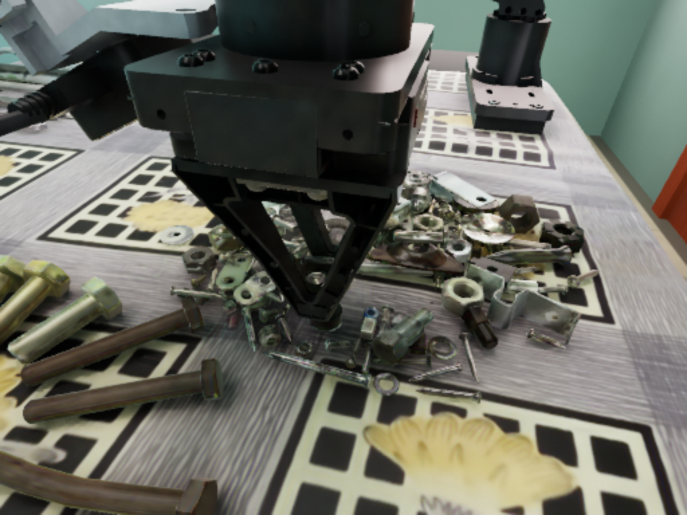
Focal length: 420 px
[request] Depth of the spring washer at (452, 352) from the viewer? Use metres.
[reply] 0.192 m.
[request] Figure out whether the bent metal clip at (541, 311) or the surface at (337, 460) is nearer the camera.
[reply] The surface at (337, 460).
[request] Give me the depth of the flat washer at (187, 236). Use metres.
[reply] 0.257 m.
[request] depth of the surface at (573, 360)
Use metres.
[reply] 0.194 m.
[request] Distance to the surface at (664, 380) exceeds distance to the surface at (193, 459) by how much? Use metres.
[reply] 0.034 m.
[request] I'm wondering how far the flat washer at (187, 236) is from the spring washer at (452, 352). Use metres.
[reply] 0.169 m.
